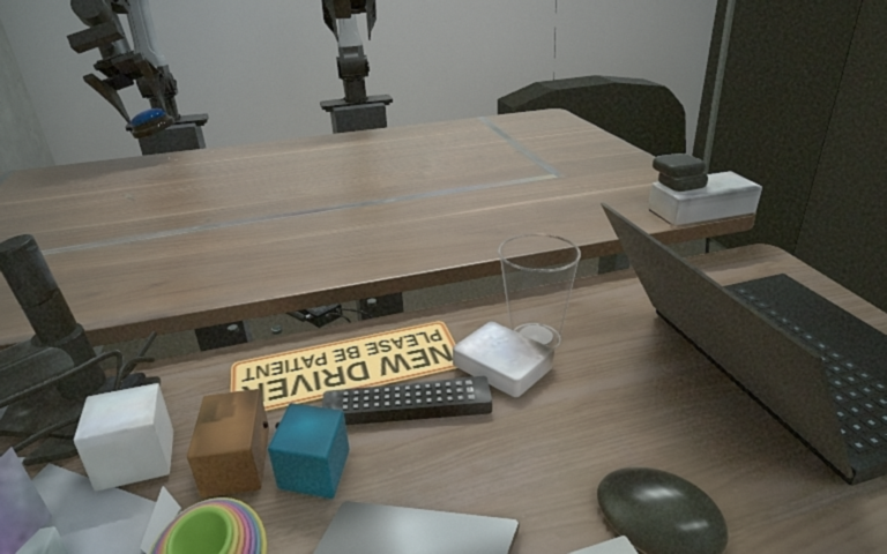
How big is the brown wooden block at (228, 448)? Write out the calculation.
True span ≈ 9.7 cm
Edge pixels: (222, 393), (234, 492)
Span in pixels = sqrt((234 - 222)^2 + (492 - 393)^2) = 100 px
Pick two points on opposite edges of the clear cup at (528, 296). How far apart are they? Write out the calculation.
True span ≈ 12.3 cm
Edge pixels: (520, 333), (543, 234)
Span in pixels = sqrt((543 - 520)^2 + (333 - 234)^2) = 102 px
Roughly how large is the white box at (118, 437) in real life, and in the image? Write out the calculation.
True span ≈ 9.1 cm
Edge pixels: (76, 447), (171, 425)
Span in pixels = sqrt((171 - 76)^2 + (447 - 425)^2) = 98 px
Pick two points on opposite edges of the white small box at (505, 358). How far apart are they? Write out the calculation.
True span ≈ 10.0 cm
Edge pixels: (464, 338), (542, 377)
Span in pixels = sqrt((542 - 464)^2 + (377 - 338)^2) = 87 px
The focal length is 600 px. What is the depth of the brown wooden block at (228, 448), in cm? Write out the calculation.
Distance = focal length * true span / span in pixels = 600 * 9.7 / 100 = 58.2 cm
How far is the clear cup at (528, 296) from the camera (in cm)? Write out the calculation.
Distance = focal length * true span / span in pixels = 600 * 12.3 / 102 = 72.4 cm
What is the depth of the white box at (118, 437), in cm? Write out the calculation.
Distance = focal length * true span / span in pixels = 600 * 9.1 / 98 = 55.7 cm
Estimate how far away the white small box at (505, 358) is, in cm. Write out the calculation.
Distance = focal length * true span / span in pixels = 600 * 10.0 / 87 = 69.0 cm
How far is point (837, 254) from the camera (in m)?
2.136
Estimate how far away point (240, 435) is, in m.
0.542
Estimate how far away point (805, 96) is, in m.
2.141
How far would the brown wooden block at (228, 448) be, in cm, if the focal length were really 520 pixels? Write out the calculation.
Distance = focal length * true span / span in pixels = 520 * 9.7 / 100 = 50.4 cm
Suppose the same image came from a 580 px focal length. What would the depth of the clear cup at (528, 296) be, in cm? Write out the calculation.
Distance = focal length * true span / span in pixels = 580 * 12.3 / 102 = 69.9 cm
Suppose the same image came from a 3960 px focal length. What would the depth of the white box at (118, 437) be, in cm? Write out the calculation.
Distance = focal length * true span / span in pixels = 3960 * 9.1 / 98 = 367.7 cm
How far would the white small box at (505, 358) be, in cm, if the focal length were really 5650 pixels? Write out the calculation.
Distance = focal length * true span / span in pixels = 5650 * 10.0 / 87 = 649.4 cm
